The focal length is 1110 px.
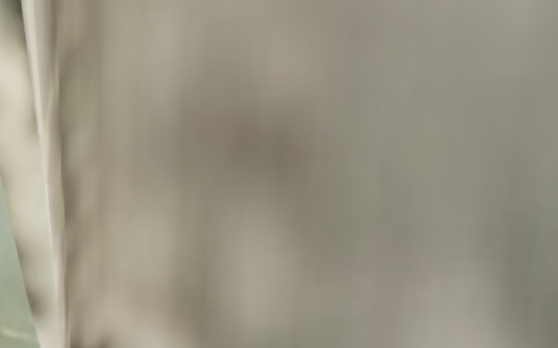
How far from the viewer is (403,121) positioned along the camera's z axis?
0.110m

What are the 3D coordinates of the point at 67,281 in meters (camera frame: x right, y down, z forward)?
(-0.025, 0.013, 0.129)

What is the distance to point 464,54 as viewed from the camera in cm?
10.9

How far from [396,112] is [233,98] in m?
0.016

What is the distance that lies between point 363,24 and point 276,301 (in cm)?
3.0

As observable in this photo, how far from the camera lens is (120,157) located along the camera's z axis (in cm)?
11.8

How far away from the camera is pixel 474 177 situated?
11.2 cm

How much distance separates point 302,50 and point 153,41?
1.6 cm

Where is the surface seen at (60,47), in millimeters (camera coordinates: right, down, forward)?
(-24, -14, 123)

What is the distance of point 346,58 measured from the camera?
110mm

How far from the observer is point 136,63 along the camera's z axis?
0.378ft

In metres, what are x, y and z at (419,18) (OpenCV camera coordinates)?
(0.014, -0.015, 0.108)

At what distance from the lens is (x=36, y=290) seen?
162 millimetres

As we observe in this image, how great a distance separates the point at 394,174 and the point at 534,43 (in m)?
0.018

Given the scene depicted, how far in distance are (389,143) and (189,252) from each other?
24 millimetres

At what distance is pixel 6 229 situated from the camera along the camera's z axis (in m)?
0.275

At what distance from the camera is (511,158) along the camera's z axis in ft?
0.367
